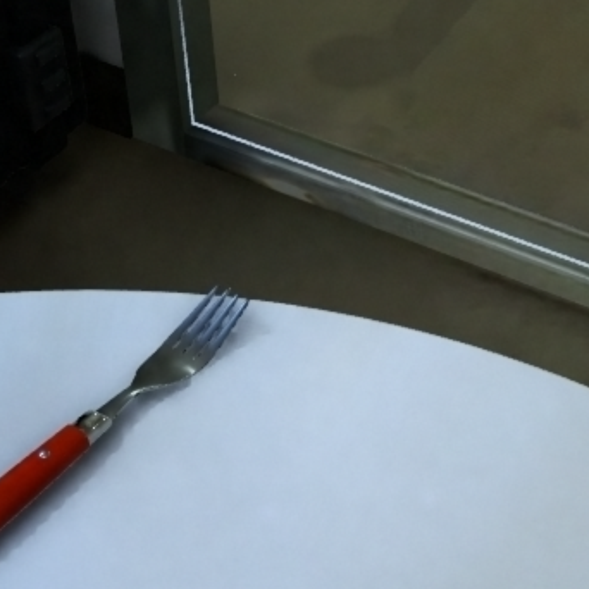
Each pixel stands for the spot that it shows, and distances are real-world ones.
- Distance of point x=248, y=303 relative to point x=49, y=562?
- ~6.9 inches
- How far apart are point x=393, y=386 and point x=410, y=352 in real space, point to point?
- ~0.9 inches
- What is the distance between the camera and point x=49, y=562?
- ~27.3 inches
- How much larger is the depth of point x=135, y=228 than that of point x=248, y=303?
- ~48.9 inches
